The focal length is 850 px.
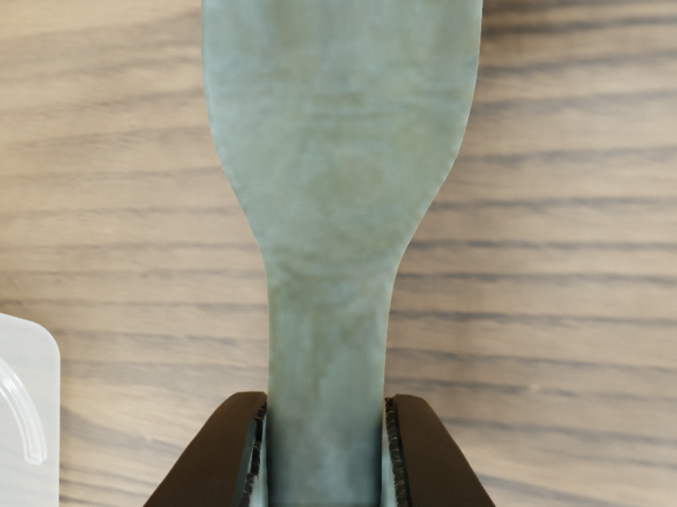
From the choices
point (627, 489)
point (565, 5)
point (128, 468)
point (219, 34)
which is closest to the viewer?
point (219, 34)

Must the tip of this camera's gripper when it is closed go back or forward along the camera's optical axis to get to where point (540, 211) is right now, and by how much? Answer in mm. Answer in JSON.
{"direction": "forward", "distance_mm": 53}

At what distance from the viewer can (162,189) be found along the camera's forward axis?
16.6cm

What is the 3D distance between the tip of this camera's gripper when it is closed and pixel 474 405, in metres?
0.07

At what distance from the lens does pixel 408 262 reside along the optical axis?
15.9 cm

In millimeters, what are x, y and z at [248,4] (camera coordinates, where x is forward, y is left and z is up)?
(76, 8, 22)

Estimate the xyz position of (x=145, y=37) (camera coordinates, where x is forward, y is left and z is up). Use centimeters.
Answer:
(15.8, 3.6, 4.1)

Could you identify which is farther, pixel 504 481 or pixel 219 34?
pixel 504 481

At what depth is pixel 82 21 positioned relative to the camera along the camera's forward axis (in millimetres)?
160

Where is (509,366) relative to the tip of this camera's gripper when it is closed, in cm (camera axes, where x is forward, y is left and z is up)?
(6.2, -3.3, 0.1)

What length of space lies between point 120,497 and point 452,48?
14.8 centimetres

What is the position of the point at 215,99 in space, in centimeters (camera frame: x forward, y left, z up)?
(7.9, 1.1, 1.4)

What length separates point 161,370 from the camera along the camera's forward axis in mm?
178

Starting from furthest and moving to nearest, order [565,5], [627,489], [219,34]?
[627,489], [565,5], [219,34]

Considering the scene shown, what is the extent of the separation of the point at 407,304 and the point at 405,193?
8.4cm

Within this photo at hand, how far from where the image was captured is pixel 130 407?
0.599 feet

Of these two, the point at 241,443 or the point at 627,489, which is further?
the point at 627,489

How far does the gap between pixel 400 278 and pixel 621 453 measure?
52 mm

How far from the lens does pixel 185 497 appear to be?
67 millimetres

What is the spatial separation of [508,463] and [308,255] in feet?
0.33

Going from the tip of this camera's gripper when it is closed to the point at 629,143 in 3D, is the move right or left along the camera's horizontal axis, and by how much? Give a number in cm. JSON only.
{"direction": "right", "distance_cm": 5.0}

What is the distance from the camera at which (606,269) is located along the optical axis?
5.97 inches

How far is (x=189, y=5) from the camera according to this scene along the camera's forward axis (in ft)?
0.51

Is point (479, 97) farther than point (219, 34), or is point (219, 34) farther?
point (479, 97)

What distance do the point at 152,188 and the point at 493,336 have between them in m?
0.07

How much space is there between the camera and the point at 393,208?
8.0 cm
